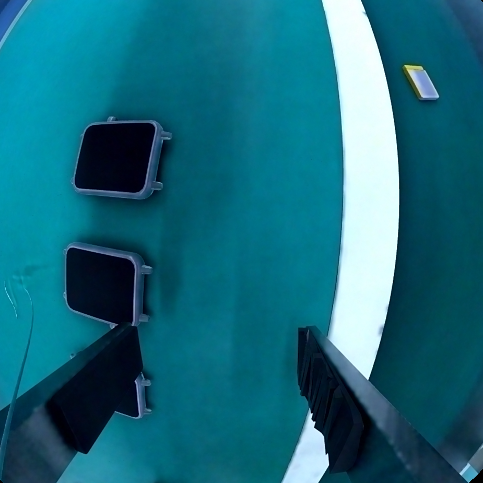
Operator: If the jaws kept going straight ahead, would they pass within 3 centimetres of the watch module @ (99, 282)?
Robot: No.
Operator: gripper axis vs the point at (293, 144): inside 5 centimetres?
Robot: No.
Operator: Operator question: how far should I jog the arm left/right and up/down to center on the small square block?
Robot: Right: 13.9 centimetres / up: 14.4 centimetres.
Operator: Question for the scene: gripper goes 4 centimetres ahead in its facing direction — is the watch module @ (99, 282) still beyond it?
Robot: No.
Operator: Distance from the end of the fingers to the point at (260, 49), please.
Robot: 15.6 centimetres.
Operator: how much do i slide the jaws over and up or down so they're lined up on the point at (286, 379)
Robot: Right: 3.6 centimetres / down: 4.0 centimetres.
Operator: Still short of the point at (286, 379) after the jaws advance 7 centimetres straight ahead?
Robot: No.
Operator: With 7 centimetres more along my pointing direction, would I still be short of the point at (293, 144)?
Robot: No.
